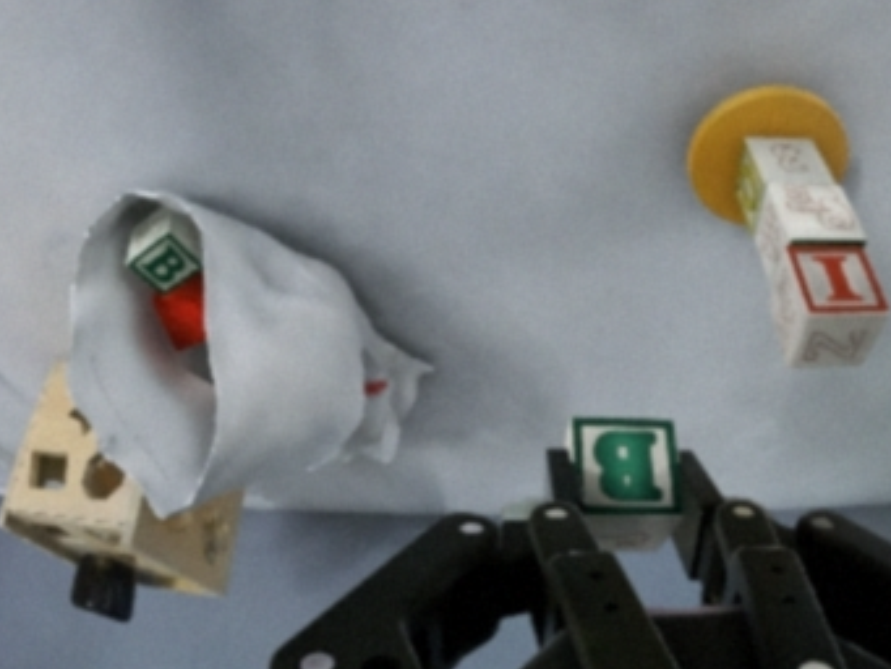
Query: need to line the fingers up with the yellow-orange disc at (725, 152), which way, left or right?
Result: Right
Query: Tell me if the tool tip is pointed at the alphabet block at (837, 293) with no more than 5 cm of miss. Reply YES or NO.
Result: NO
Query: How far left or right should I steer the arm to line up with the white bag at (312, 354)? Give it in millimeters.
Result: 123 mm left
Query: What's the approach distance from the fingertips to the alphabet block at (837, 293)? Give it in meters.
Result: 0.011 m
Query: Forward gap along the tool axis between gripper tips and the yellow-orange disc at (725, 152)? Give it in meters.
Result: 0.080 m
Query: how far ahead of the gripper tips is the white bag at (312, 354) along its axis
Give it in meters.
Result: 0.097 m
